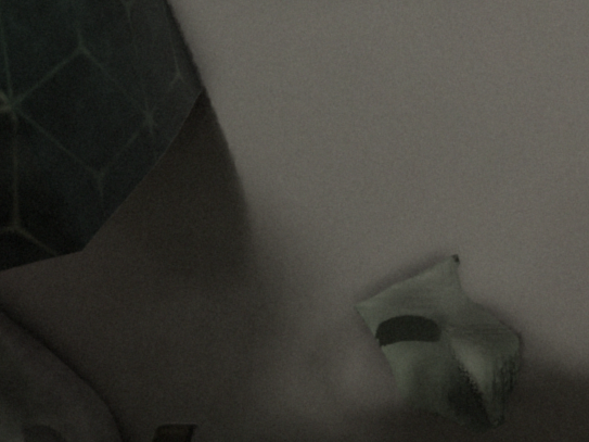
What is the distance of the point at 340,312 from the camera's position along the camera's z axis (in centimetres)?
40.4

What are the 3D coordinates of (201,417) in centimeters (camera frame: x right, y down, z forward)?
(-5.6, 11.9, 46.5)

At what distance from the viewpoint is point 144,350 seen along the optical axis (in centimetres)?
43.9

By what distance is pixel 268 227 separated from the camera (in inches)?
14.91

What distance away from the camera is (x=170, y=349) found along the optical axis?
1.430 ft

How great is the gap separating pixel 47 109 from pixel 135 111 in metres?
0.049

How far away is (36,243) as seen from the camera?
23.6 cm

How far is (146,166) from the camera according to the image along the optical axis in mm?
272

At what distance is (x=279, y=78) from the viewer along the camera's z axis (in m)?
0.332

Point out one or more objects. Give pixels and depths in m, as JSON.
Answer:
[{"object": "white crumpled cloth", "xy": [17, 383], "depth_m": 0.439}, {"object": "paper tissue", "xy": [436, 346], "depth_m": 0.397}]

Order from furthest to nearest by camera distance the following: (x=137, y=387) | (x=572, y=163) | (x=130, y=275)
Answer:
(x=137, y=387) > (x=130, y=275) > (x=572, y=163)

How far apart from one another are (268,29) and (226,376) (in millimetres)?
214

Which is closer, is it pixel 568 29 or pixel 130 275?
pixel 568 29

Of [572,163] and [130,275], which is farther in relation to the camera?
[130,275]

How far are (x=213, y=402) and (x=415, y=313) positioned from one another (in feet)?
0.464

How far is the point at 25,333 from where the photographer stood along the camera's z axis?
1.437 feet

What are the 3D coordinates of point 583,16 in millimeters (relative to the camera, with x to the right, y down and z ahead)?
(120, -85, 296)

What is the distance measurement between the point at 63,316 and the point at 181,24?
0.632ft
